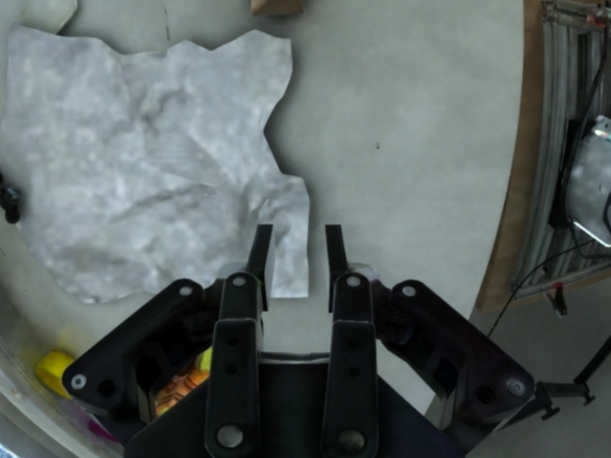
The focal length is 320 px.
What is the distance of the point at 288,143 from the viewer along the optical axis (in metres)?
0.150

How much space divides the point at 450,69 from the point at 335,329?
0.130 meters

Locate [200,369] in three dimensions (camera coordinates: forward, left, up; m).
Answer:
(0.210, 0.077, -0.105)

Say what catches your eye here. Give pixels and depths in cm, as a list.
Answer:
- tiny toy buggy (5, 201): 15.1 cm
- window sill (55, 425): 23.1 cm
- pale rounded slab (53, 1): 10.0 cm

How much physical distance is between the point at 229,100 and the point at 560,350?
4.433 feet

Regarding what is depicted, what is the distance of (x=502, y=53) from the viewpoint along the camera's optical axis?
0.402 ft

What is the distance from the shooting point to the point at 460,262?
190mm

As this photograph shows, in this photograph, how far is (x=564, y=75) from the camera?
0.278 m

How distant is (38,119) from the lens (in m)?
0.134

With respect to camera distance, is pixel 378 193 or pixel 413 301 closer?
pixel 413 301

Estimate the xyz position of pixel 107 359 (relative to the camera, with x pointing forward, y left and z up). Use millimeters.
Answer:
(73, 56, -38)

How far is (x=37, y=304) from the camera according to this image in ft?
0.738

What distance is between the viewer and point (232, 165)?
0.150 metres

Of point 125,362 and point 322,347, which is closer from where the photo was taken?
point 125,362

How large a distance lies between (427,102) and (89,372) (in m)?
0.173

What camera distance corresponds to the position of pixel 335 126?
0.146 m

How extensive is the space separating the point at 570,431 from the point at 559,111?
3.254 feet

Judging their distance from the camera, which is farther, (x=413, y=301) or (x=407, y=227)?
(x=407, y=227)
